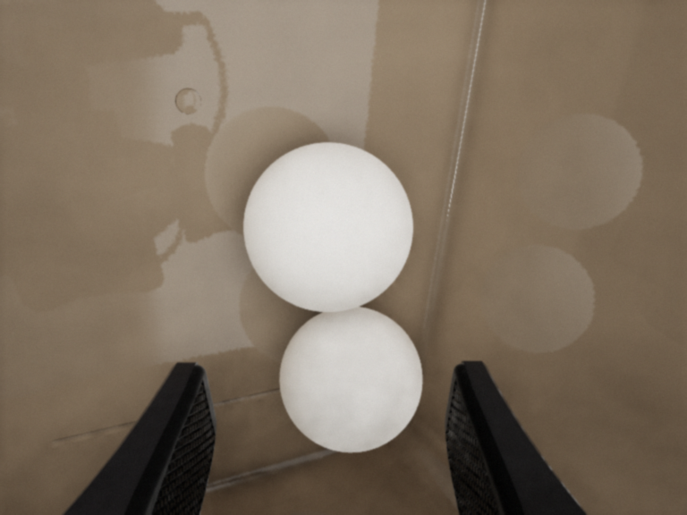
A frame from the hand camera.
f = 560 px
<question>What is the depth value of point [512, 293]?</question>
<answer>Roughly 0.165 meters from the viewpoint.</answer>
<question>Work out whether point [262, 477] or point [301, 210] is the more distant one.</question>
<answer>My answer is point [262, 477].</answer>
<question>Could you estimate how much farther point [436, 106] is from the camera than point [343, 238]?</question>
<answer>Looks like 0.043 meters.</answer>
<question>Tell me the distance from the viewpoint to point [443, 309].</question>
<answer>Around 0.189 meters.</answer>
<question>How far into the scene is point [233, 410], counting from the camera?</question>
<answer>Close to 0.174 meters.</answer>
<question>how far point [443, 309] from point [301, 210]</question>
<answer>Looks like 0.088 meters.</answer>
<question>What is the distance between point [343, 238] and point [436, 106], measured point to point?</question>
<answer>About 0.064 meters, straight-line.</answer>
